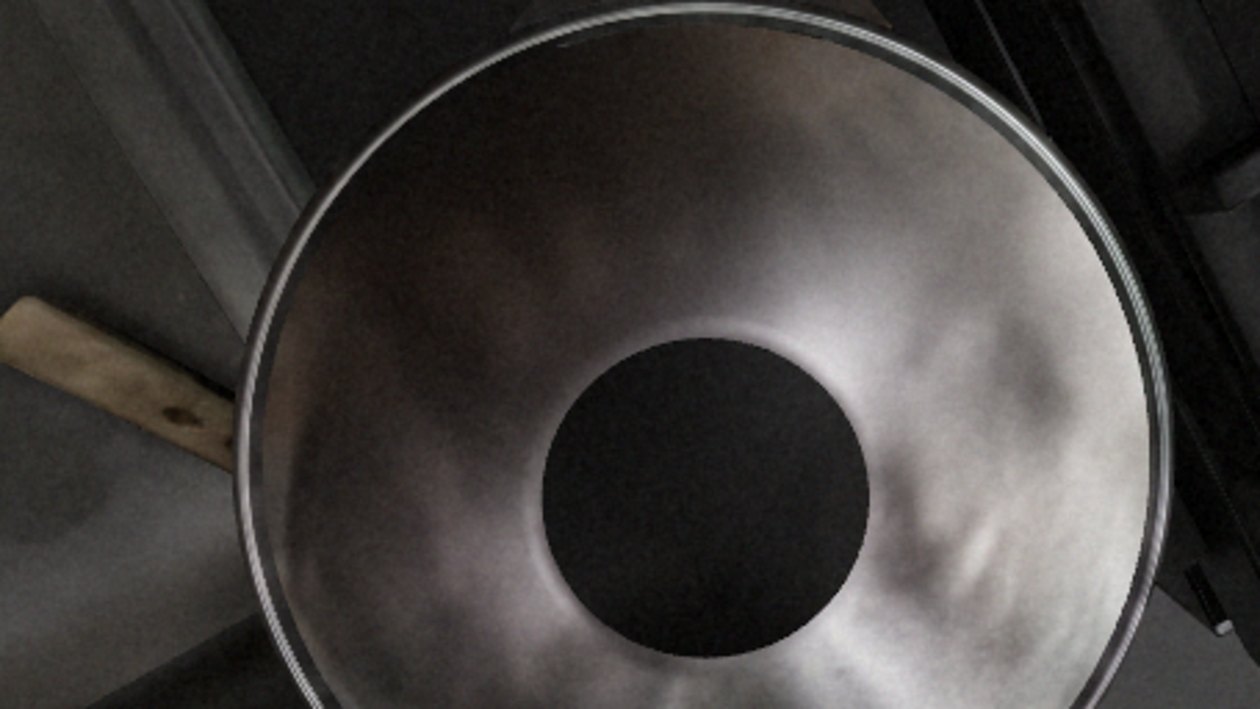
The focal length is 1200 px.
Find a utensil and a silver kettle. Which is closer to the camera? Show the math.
Utensil: at (156, 386), depth ~ 48.3 cm
Silver kettle: at (749, 605), depth ~ 14.4 cm
Compare the depths: 14.4 < 48.3
Closer: silver kettle
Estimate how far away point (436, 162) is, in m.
0.14
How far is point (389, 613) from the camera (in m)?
0.15
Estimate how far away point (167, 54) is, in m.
0.34
